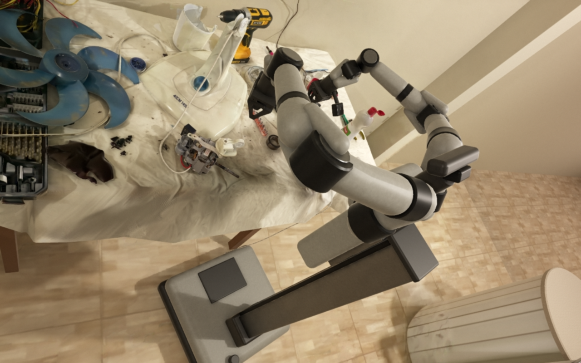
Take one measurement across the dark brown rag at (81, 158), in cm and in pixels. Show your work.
True size ≈ 7.9 cm
Edge pixels: (75, 174), (88, 144)
Size in pixels = sqrt((88 - 75)^2 + (174 - 144)^2) = 33 px
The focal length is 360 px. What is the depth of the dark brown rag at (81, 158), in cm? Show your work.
Depth = focal length * true size / size in pixels = 360 * 7.9 / 33 = 86.2 cm
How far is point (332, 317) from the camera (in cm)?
213.6
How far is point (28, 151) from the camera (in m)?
0.82
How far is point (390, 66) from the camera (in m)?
1.96
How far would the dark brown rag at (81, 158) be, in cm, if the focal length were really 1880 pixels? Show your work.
Depth = focal length * true size / size in pixels = 1880 * 7.9 / 33 = 450.1 cm
